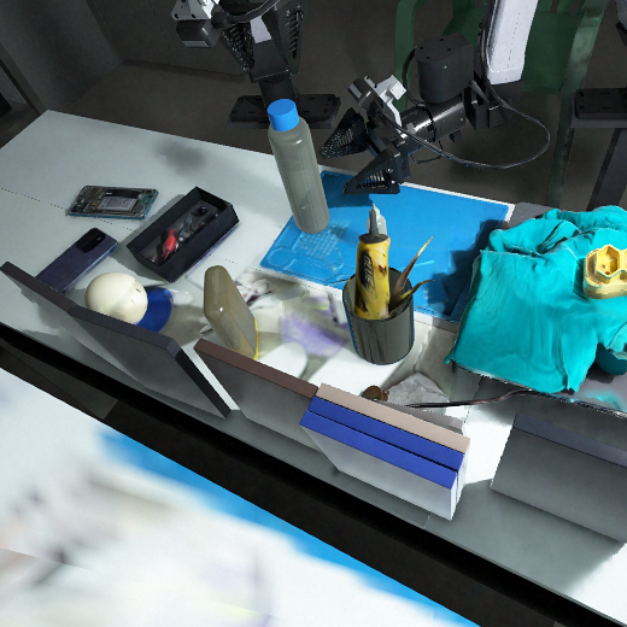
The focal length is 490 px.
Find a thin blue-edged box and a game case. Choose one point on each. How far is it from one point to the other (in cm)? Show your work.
Thin blue-edged box: at (406, 482), depth: about 42.8 cm
Game case: at (598, 500), depth: about 42.5 cm
Offset across the image: about 16.7 cm
Depth offset = 42.8 - 42.5 = 0.3 cm
Straight-line distance = sqrt(offset across the image^2 + depth offset^2) = sqrt(16.7^2 + 0.3^2) = 16.7 cm
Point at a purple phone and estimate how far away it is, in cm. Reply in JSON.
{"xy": [88, 255], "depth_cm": 81.0}
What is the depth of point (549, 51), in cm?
152.1
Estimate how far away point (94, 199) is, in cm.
89.1
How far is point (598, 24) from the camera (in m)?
1.260
